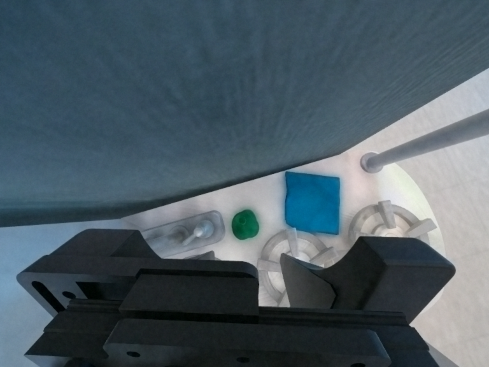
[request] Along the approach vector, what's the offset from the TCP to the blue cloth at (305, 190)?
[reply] I'd say 157 mm.
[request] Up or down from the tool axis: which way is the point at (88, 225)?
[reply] To aim directly at the point at (88, 225), the end effector must shift, in its own frame, down.
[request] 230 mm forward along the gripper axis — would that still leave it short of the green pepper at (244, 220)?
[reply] nope
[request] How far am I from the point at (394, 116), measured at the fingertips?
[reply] About 231 mm.
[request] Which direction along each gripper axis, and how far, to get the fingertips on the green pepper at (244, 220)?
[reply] Move 7 mm left, 40 mm down and 101 mm forward.
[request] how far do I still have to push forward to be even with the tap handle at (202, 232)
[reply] 75 mm or so.
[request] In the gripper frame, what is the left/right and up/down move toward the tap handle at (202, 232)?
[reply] In the end effector's frame, pointing the fingers straight at the tap handle at (202, 232) calls for a shift of 69 mm left and 44 mm down.
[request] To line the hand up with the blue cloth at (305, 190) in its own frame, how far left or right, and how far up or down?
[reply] Aligning the claw with the blue cloth at (305, 190) in the end effector's frame takes 107 mm right and 11 mm down.
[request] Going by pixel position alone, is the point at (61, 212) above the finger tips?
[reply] Yep.
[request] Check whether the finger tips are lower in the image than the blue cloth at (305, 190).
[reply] Yep.
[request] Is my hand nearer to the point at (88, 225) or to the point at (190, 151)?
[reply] It's the point at (190, 151).
